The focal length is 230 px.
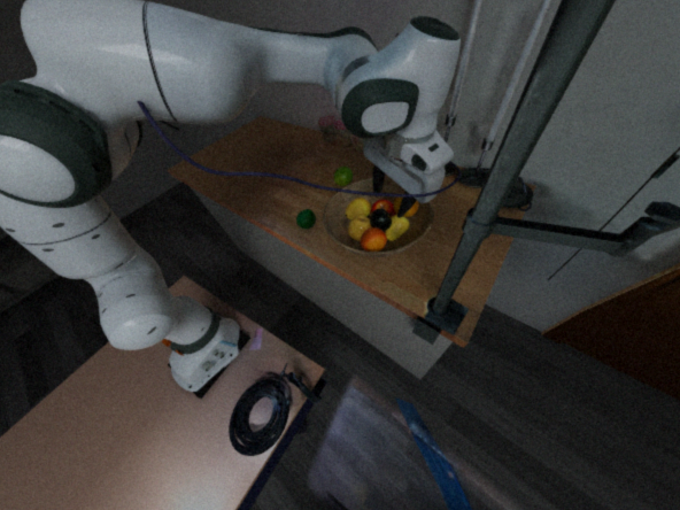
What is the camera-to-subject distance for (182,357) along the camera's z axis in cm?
65.0

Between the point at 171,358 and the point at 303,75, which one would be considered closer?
the point at 303,75

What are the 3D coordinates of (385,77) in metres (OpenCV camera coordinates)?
(0.063, -0.236, 0.303)

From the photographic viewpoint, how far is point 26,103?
21.4 centimetres

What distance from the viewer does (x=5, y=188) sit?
0.23 meters

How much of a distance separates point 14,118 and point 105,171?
0.219 feet

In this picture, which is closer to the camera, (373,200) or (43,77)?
(43,77)

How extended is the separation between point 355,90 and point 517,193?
0.72 metres

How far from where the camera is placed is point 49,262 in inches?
13.78

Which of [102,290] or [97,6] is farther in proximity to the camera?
[102,290]

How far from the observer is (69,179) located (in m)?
0.24

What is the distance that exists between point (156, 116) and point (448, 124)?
2.668 feet

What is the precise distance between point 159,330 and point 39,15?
16.96 inches

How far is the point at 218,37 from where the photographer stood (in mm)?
252

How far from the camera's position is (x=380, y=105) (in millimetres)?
314

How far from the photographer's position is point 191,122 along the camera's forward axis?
295 millimetres

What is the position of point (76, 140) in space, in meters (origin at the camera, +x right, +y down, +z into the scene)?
(-0.261, -0.115, 0.235)
